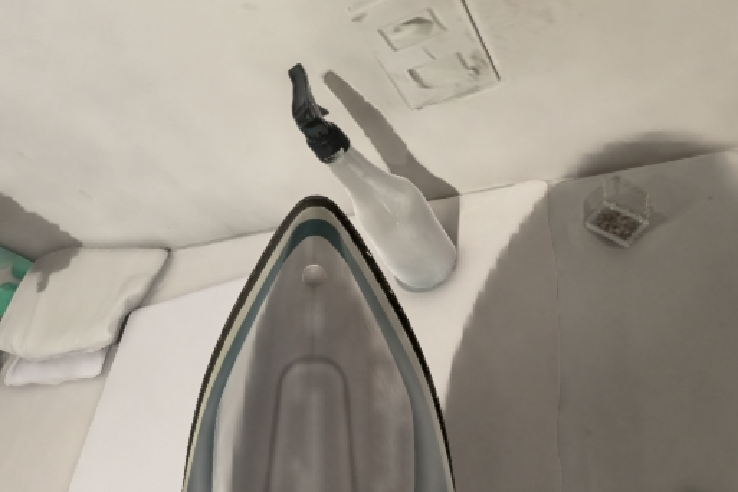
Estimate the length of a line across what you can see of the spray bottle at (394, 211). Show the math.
Physical size ≈ 6.4 cm
Opposite edges: (364, 231), (422, 195)
Apparent size = sqrt((422 - 364)^2 + (231 - 195)^2) = 68 px
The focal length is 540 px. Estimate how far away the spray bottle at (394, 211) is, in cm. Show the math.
Distance from the camera = focal length * physical size / apparent size = 540 * 6.4 / 68 = 50.8 cm
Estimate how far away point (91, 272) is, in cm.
86.0
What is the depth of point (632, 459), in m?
0.374
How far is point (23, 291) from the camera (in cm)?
91.7
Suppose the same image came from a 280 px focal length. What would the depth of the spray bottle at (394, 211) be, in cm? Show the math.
Distance from the camera = focal length * physical size / apparent size = 280 * 6.4 / 68 = 26.4 cm
